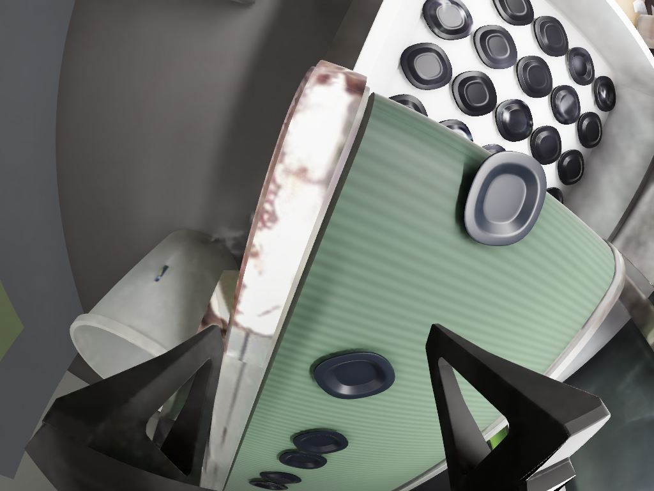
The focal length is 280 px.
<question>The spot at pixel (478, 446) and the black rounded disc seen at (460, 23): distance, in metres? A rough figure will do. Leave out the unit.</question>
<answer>0.40</answer>
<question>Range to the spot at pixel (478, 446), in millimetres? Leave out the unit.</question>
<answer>74</answer>
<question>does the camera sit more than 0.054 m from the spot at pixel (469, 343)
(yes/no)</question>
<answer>Yes</answer>
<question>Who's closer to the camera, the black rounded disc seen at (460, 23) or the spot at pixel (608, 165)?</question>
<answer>black rounded disc seen at (460, 23)</answer>
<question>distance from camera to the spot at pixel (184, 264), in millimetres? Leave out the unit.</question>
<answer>1081</answer>
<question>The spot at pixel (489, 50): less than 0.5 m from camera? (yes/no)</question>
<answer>Yes</answer>
